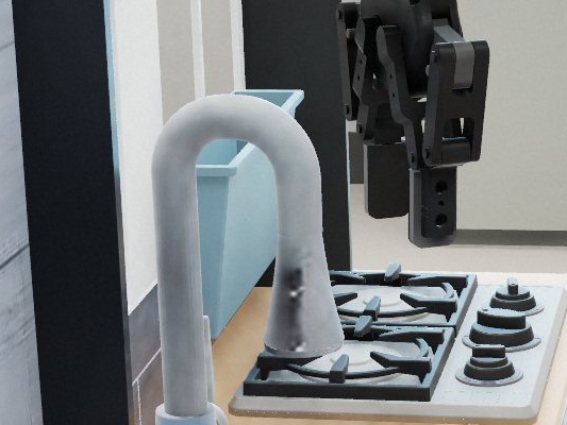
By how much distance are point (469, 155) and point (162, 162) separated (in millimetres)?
341

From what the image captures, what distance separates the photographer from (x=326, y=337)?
1.326 metres

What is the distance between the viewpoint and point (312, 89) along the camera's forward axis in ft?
6.002

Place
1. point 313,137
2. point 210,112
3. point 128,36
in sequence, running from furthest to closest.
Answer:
point 313,137 > point 128,36 > point 210,112

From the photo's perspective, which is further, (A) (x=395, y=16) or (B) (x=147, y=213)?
(B) (x=147, y=213)

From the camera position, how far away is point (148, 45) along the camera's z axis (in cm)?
154.3

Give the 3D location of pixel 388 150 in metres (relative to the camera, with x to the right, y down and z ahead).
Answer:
(0.052, -0.031, 1.112)

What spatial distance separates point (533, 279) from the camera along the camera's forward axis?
187.3 centimetres

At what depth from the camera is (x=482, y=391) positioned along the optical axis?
158.0 centimetres

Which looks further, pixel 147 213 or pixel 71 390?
pixel 147 213

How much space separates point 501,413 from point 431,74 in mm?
570

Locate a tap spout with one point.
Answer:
(301, 271)

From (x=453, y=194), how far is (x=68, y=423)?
11.06 inches

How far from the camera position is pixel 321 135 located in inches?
72.36

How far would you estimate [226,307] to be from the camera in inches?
63.83

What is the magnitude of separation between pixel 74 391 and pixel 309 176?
199 millimetres

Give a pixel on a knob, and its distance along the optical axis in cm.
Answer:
(487, 326), 167.9 cm

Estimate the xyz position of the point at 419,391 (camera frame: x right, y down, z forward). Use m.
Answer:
(0.094, 0.124, 1.563)

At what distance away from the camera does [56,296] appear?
1.197 meters
